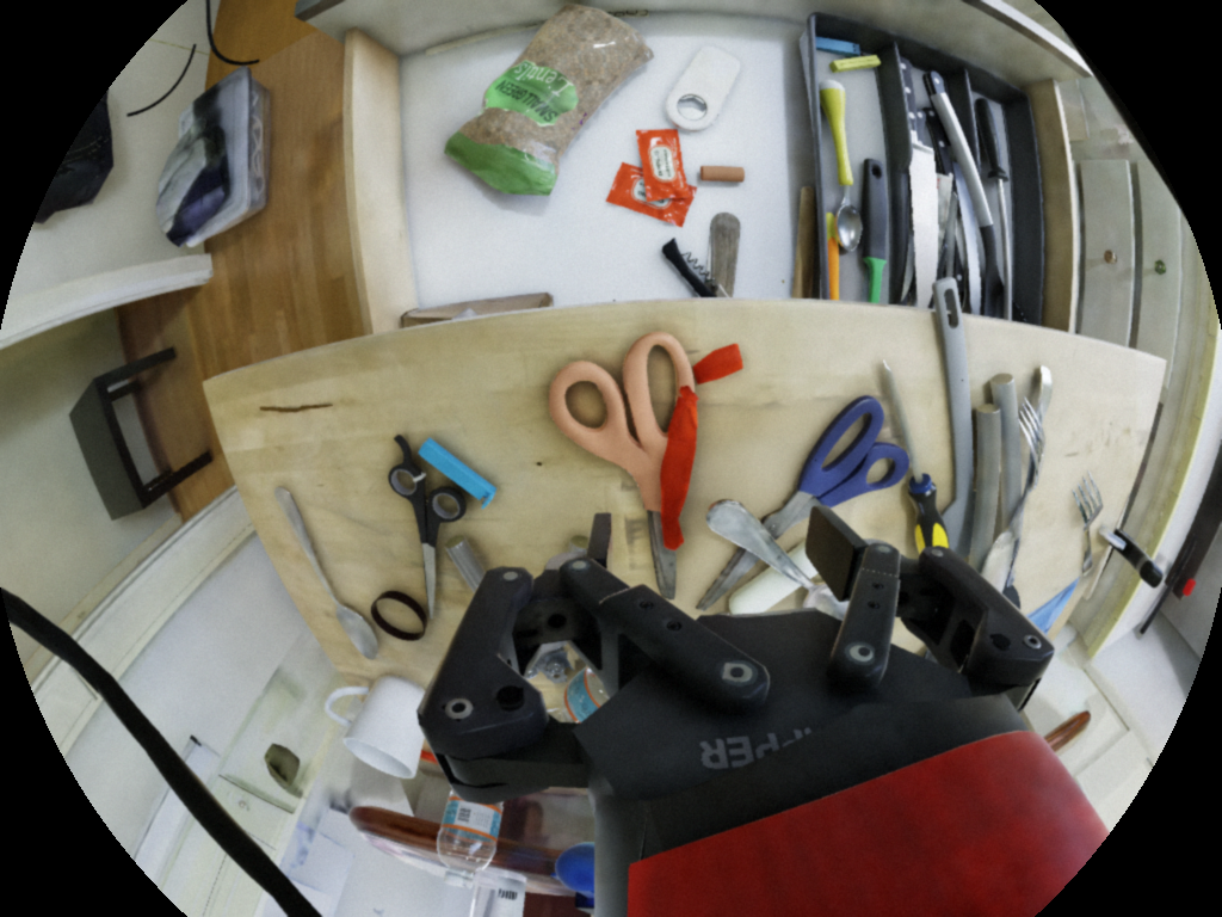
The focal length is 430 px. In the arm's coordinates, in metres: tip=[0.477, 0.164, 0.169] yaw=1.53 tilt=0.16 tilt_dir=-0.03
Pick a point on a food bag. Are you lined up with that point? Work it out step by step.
Food bag: pixel (529, 110)
Where the gripper would land: (683, 435)
Gap right in the image ≈ -0.109 m
Gap up in the image ≈ 0.250 m
Image right, in the arm's axes = (cos(yaw), sin(yaw)) = (cos(1.53), sin(1.53)) = (0.041, 0.999)
Image up, in the arm's axes = (-sin(yaw), cos(yaw)) = (-0.999, 0.041)
Move = gap right · image right + gap up · image up = -0.109 · (0.041, 0.999) + 0.250 · (-0.999, 0.041) = (-0.254, -0.099) m
Goal = tip + move = (0.477, 0.164) + (-0.254, -0.099) = (0.223, 0.065) m
Length of the move = √((-0.254)² + (-0.099)²) = 0.273 m
Lined up (within 0.02 m)? 0.273 ≥ 0.02, so no
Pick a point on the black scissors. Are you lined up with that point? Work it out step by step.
Black scissors: pixel (426, 519)
Where the gripper would land: (683, 435)
Gap right in the image ≈ -0.181 m
Gap up in the image ≈ -0.064 m
Image right, in the arm's axes = (cos(yaw), sin(yaw)) = (cos(1.53), sin(1.53)) = (0.041, 0.999)
Image up, in the arm's axes = (-sin(yaw), cos(yaw)) = (-0.999, 0.041)
Move = gap right · image right + gap up · image up = -0.181 · (0.041, 0.999) + (-0.064) · (-0.999, 0.041) = (0.057, -0.183) m
Goal = tip + move = (0.477, 0.164) + (0.057, -0.183) = (0.534, -0.019) m
Length of the move = √(0.057² + (-0.183)²) = 0.192 m
Lined up (within 0.02 m)? 0.192 ≥ 0.02, so no
